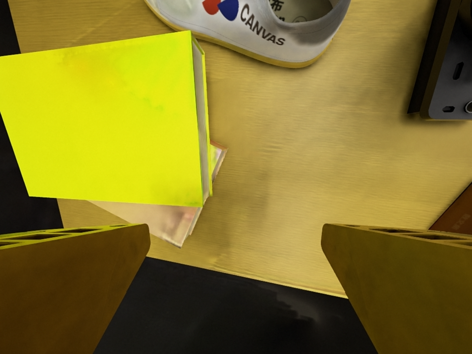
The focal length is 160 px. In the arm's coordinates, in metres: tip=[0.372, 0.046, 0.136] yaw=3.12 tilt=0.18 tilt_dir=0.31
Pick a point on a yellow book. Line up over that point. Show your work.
Yellow book: pixel (129, 95)
Going straight down, the gripper lands at: (253, 170)
Gap right in the picture ≈ -0.128 m
Gap up in the picture ≈ 0.093 m
Picture right, in the arm's axes = (cos(yaw), sin(yaw)) = (cos(3.12), sin(3.12)) = (-1.000, 0.022)
Picture up, in the arm's axes = (-sin(yaw), cos(yaw)) = (-0.022, -1.000)
Move = gap right * picture right + gap up * picture up = -0.128 * (-1.000, 0.022) + 0.093 * (-0.022, -1.000) = (0.126, -0.096) m
Target = tip + move = (0.372, 0.046) + (0.126, -0.096) = (0.498, -0.050) m
Length of the move = sqrt(0.126^2 + (-0.096)^2) = 0.158 m
Lined up before moving (within 0.02 m)? 0.158 >= 0.02, so no
